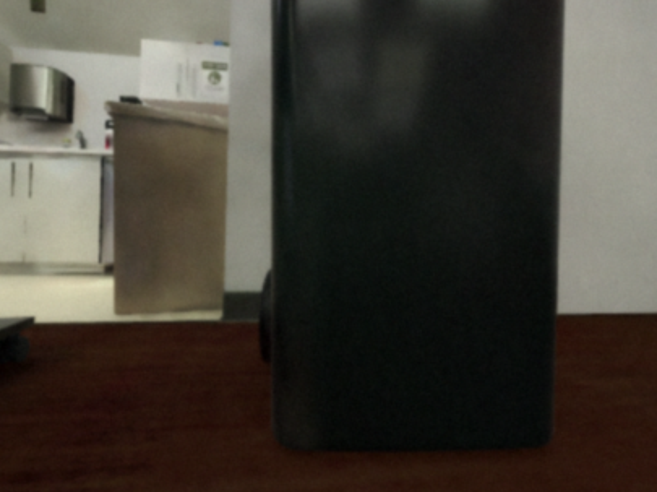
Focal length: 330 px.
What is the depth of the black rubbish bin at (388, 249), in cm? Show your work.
Real size ≈ 34.8 cm
Edges: (271, 147), (561, 151)
Apparent size = √((561 - 271)² + (151 - 147)²) = 290 px
Depth = focal length · real size / apparent size = 330 · 34.8 / 290 = 39.6 cm
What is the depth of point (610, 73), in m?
1.21
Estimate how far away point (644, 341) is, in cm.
88.2
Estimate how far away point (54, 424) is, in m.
0.45
